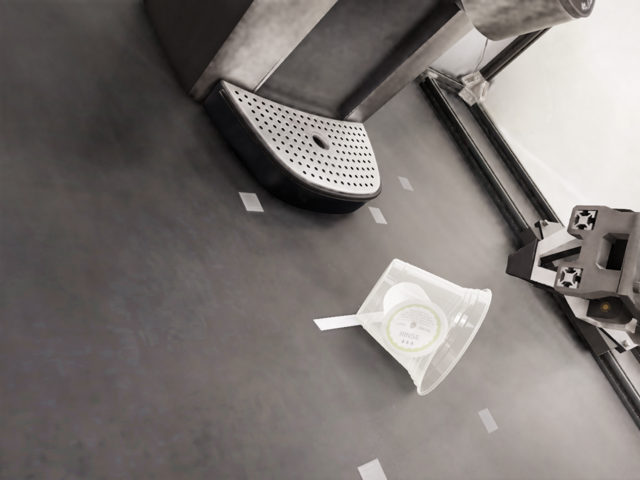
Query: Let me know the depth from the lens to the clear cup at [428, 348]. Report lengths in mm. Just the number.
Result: 400
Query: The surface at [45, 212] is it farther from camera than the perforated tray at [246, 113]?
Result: No
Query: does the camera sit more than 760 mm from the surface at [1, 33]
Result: No
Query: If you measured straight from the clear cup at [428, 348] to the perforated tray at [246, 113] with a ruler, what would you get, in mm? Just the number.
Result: 228
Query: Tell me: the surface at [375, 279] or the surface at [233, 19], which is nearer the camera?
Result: surface at [233, 19]
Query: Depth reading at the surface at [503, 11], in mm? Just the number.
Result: 375
